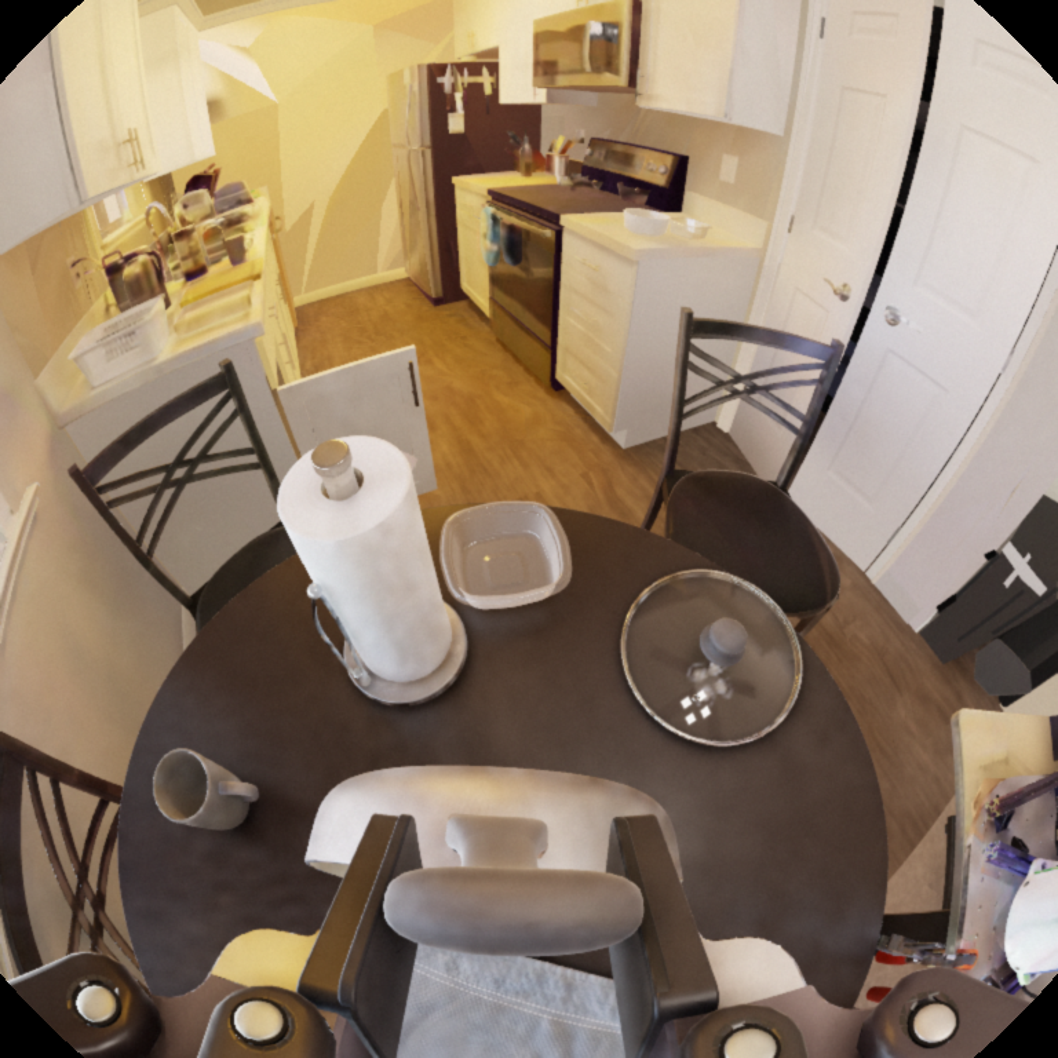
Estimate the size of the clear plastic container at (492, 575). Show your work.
True size ≈ 18.0 cm
Opposite edges: (440, 567), (568, 541)
Size in the image = sqrt((568 - 440)^2 + (567 - 541)^2) = 131 px
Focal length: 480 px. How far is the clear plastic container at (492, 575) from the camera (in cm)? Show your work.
Distance = focal length * true size / size in the image = 480 * 18.0 / 131 = 66.0 cm
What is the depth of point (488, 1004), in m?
0.322
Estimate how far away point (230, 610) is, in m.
0.637
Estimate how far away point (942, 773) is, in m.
1.040
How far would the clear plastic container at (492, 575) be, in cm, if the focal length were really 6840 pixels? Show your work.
Distance = focal length * true size / size in the image = 6840 * 18.0 / 131 = 939.8 cm
